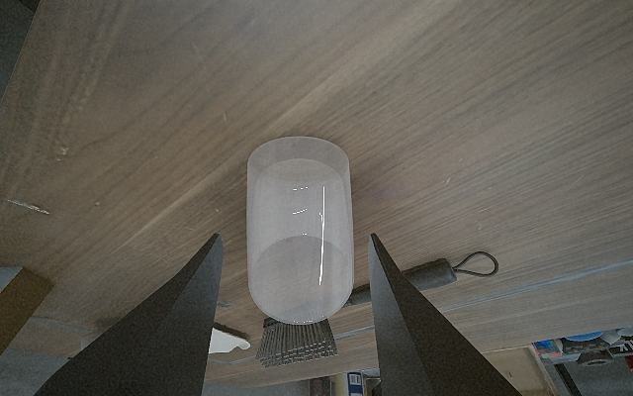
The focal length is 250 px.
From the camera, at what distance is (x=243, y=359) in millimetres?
567

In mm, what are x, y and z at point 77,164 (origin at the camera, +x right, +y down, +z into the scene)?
(-170, -24, 180)

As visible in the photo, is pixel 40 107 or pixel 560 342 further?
pixel 560 342

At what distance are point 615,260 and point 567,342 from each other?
60.5 cm

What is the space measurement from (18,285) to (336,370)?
633 millimetres

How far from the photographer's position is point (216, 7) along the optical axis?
0.116 metres

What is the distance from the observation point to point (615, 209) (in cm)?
21.4

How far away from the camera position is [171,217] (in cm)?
22.0

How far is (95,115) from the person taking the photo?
0.502ft

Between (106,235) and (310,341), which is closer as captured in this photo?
(106,235)

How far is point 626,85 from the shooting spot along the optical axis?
0.141 meters

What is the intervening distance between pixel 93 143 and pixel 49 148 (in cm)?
3.2

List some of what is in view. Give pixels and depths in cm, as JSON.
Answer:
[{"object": "gray brush", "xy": [282, 344], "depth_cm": 35.3}, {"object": "translucent cup", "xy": [315, 209], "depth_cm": 12.5}]

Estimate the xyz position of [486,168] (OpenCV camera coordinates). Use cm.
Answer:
(12.3, -2.1, 18.3)

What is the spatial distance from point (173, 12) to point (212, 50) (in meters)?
0.021

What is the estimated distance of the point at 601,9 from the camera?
4.59 inches

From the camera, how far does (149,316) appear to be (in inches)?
3.22

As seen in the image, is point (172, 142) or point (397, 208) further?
point (397, 208)
